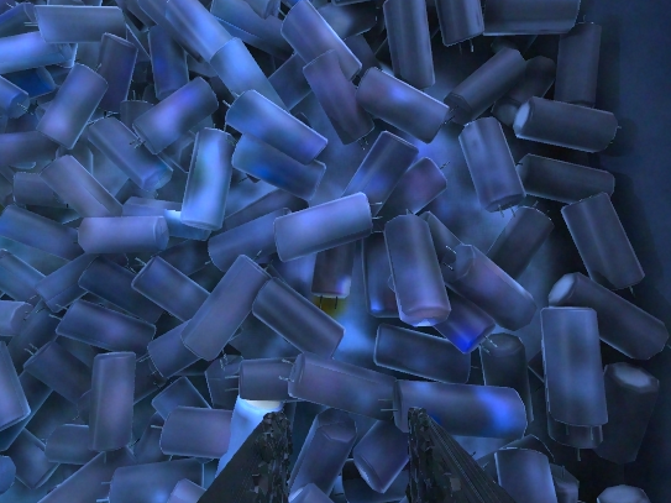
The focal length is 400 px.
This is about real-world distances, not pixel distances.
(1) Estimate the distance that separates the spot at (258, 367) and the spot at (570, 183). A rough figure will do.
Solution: About 11 centimetres.
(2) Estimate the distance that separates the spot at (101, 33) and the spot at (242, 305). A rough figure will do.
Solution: About 13 centimetres.
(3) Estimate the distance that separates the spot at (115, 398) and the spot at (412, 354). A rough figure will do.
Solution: About 9 centimetres.
